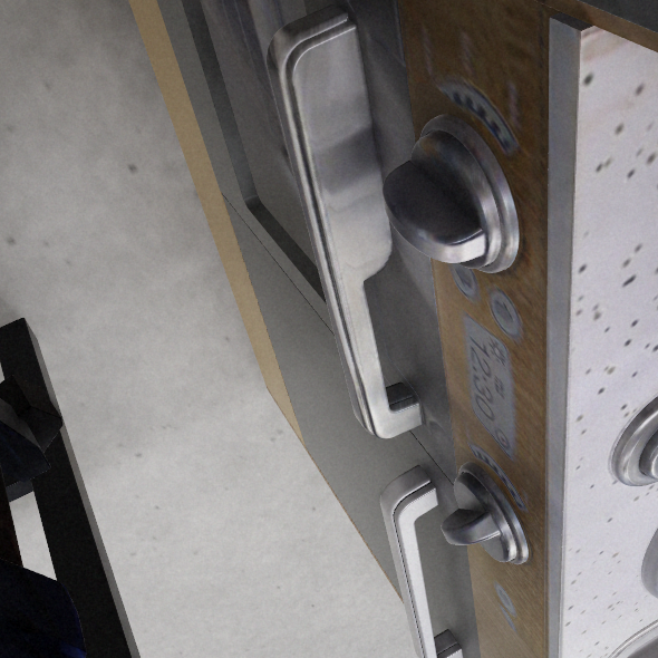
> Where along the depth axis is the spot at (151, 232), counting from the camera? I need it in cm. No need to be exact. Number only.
85
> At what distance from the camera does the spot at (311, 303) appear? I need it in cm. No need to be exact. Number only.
57
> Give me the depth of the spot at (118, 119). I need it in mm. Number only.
771
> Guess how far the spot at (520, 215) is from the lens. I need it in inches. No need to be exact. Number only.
10
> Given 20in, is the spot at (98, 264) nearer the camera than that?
No.
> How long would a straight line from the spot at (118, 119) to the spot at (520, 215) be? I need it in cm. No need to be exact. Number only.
61
